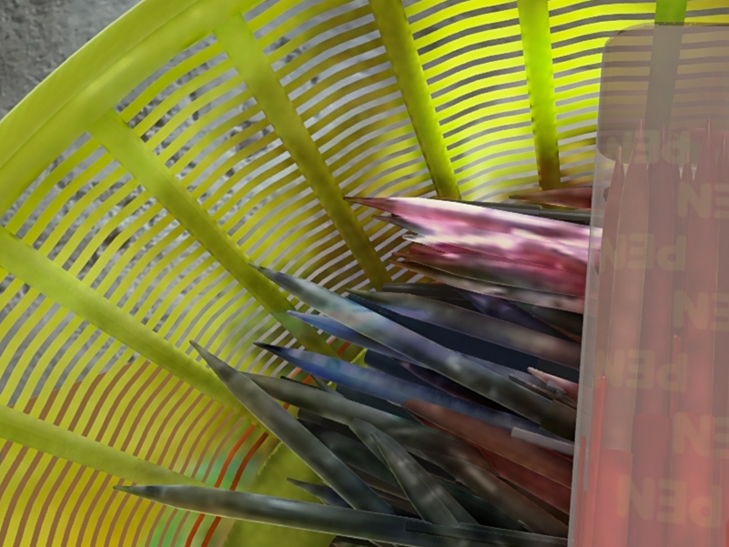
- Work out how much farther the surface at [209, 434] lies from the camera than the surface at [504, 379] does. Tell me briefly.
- Roughly 0.061 m.
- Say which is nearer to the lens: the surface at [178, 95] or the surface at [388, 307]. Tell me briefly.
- The closer one is the surface at [178, 95].
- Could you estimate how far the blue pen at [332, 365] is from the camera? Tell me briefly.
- The camera is 0.280 m from the blue pen at [332, 365].
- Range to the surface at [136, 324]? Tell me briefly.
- About 0.270 m from the camera.
